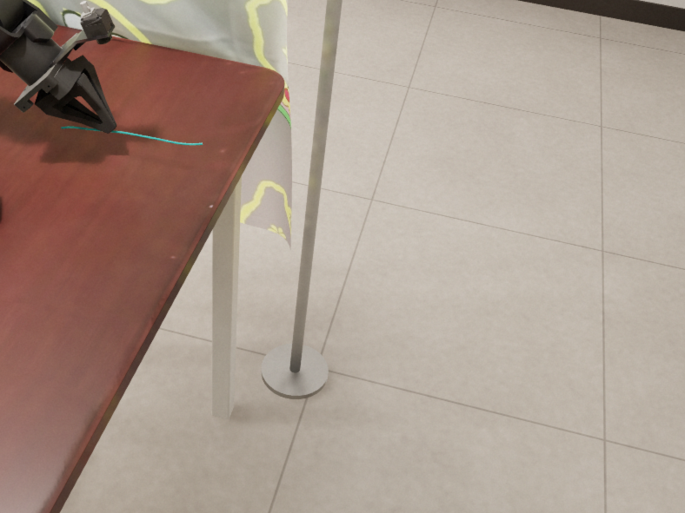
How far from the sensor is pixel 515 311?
1.955 metres

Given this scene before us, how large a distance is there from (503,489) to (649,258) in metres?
0.848

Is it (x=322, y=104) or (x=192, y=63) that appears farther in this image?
(x=322, y=104)

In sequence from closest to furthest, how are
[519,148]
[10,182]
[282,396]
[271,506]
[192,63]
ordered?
[10,182] → [192,63] → [271,506] → [282,396] → [519,148]

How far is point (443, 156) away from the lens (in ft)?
7.828

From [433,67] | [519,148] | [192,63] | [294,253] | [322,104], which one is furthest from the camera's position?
[433,67]

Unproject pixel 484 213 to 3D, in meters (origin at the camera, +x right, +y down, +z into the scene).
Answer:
(0.372, -0.114, 2.215)

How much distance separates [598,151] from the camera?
248.8 cm

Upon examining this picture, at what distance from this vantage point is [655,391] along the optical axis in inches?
71.71

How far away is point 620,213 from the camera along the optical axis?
2277mm

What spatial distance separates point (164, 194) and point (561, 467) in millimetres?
1046

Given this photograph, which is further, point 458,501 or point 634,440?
point 634,440

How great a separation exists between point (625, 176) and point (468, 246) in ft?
1.994

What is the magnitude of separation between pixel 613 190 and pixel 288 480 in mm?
1309

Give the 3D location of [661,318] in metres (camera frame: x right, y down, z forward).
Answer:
(0.745, 0.144, 1.992)

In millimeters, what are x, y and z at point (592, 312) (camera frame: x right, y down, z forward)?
(583, 130, 1981)

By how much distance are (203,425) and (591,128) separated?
1.573 metres

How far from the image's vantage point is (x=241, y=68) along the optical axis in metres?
1.200

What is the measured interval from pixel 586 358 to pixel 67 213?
1293 millimetres

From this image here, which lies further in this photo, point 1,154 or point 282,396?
point 282,396

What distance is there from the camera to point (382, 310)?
1.911 metres

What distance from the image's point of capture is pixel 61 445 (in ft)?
2.330

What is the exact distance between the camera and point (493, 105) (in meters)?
2.619
